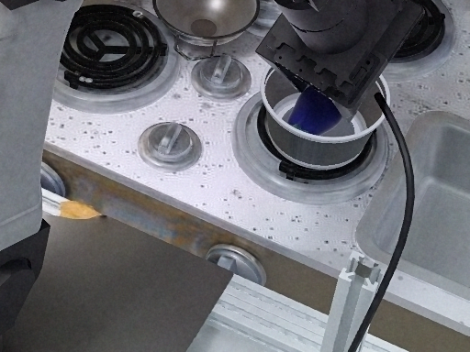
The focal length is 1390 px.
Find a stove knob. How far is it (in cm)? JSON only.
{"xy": [162, 143], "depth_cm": 116.3}
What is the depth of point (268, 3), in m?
1.284
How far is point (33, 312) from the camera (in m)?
0.987
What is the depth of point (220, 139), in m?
1.197
